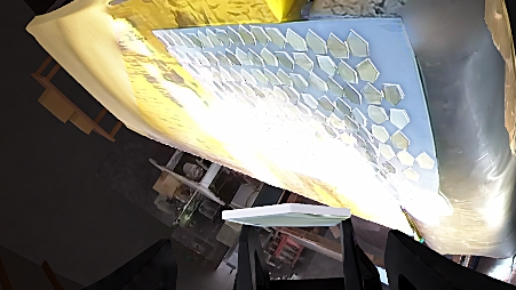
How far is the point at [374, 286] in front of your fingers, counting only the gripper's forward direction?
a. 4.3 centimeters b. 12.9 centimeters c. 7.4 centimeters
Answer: a.
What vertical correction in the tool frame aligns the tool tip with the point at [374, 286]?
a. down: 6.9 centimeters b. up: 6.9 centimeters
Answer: a.
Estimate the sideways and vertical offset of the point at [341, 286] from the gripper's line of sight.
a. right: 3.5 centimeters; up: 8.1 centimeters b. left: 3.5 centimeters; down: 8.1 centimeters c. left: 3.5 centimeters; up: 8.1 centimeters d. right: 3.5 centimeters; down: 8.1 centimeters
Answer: d.
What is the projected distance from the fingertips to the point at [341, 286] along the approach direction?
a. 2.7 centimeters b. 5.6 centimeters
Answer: b.
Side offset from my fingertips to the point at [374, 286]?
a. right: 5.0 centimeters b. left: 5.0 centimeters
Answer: a.
